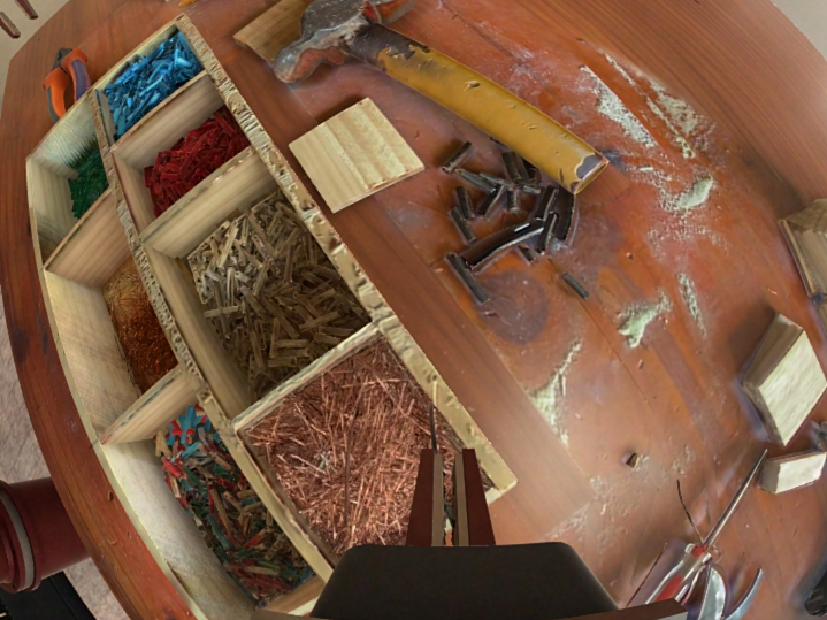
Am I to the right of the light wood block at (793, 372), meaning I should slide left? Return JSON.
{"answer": false}

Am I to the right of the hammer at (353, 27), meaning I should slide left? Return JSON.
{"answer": true}

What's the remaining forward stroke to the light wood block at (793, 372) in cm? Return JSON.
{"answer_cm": 7}

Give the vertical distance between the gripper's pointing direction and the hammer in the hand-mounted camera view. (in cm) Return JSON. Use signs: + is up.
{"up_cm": 19}

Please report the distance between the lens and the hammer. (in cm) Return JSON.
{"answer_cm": 18}

